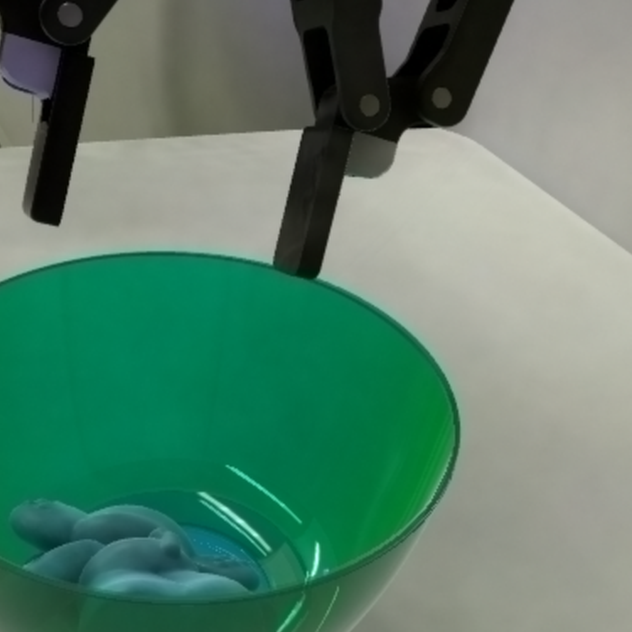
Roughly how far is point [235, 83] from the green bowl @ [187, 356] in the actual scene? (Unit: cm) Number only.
74.0
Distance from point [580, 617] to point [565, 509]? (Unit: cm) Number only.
5.4
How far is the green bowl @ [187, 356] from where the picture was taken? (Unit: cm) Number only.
36.0
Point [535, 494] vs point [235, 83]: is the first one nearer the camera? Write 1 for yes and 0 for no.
1
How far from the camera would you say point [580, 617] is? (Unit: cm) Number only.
34.4
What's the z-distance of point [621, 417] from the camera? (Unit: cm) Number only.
44.6
